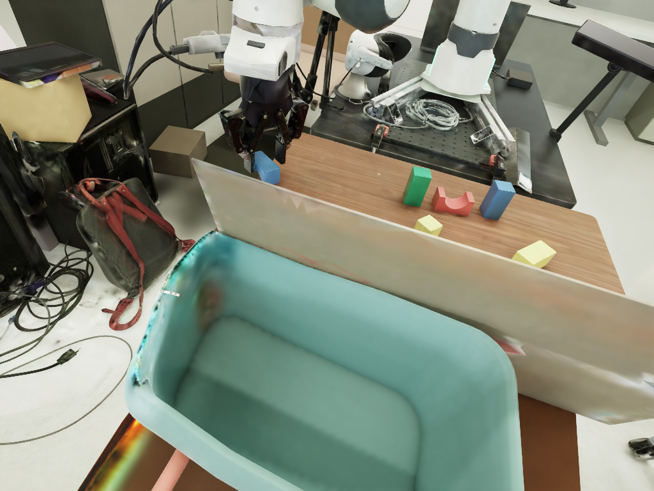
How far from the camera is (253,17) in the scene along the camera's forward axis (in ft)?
1.370

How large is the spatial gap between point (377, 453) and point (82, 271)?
50.80 inches

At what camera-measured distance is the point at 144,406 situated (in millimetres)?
345

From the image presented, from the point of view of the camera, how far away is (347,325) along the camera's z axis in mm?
481

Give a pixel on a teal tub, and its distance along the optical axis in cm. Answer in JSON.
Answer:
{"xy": [237, 350], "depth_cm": 53.2}

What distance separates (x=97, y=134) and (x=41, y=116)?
180mm

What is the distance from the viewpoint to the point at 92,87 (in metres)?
1.288

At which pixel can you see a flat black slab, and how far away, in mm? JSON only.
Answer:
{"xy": [35, 66], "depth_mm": 999}

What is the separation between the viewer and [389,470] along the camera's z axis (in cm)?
44.3

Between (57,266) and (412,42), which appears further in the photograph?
(412,42)

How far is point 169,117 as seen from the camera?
1878mm

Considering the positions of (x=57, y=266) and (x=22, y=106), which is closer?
(x=22, y=106)

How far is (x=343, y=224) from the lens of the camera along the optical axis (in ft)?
1.147

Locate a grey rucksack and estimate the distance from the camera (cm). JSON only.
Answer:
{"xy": [122, 212], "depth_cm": 119.9}

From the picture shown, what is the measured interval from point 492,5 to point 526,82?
50.5cm

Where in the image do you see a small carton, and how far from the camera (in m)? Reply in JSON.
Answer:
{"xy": [176, 157], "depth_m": 1.717}

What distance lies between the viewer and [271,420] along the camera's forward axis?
1.538 ft

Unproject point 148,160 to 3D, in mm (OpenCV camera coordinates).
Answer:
(-729, -345, 1477)

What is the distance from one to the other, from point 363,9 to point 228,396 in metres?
0.505

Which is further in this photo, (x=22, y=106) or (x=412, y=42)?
(x=412, y=42)

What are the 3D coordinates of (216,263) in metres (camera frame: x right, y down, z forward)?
(-0.151, 0.024, 0.492)

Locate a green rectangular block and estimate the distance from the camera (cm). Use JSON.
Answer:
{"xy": [414, 194], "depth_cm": 59.7}
